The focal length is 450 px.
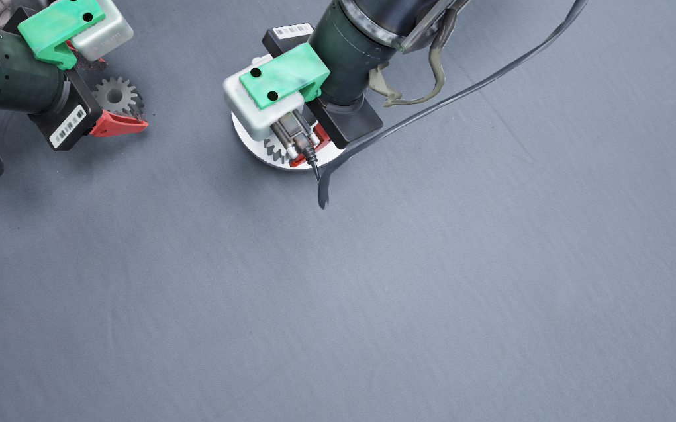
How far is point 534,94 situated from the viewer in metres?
0.530

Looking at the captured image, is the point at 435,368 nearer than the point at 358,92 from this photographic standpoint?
No

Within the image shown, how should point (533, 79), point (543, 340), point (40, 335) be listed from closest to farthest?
1. point (40, 335)
2. point (543, 340)
3. point (533, 79)

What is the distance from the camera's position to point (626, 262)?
50.2 centimetres

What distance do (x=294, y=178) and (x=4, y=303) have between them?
29.3 cm

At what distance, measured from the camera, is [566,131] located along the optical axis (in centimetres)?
52.6

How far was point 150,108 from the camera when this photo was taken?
470 millimetres

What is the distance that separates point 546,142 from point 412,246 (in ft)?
0.668

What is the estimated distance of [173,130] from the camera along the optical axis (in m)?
0.468

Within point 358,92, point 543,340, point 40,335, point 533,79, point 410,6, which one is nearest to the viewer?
point 410,6

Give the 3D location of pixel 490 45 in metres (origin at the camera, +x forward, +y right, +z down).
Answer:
(0.536, 0.181, -0.196)

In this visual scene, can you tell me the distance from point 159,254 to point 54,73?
18.3 centimetres

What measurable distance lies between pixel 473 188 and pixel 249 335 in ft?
0.930

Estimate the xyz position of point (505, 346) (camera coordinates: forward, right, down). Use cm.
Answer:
(46.6, 17.3, 14.0)

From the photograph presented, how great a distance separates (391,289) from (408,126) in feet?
0.591

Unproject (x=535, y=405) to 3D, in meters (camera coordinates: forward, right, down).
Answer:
(0.458, 0.201, 0.198)

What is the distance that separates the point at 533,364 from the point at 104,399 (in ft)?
1.372

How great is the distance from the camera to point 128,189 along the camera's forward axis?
451mm

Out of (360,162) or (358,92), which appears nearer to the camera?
(358,92)

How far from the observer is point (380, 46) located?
298 millimetres

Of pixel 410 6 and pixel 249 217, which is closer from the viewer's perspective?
pixel 410 6

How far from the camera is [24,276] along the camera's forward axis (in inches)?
16.64

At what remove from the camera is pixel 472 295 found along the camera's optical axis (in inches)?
18.61
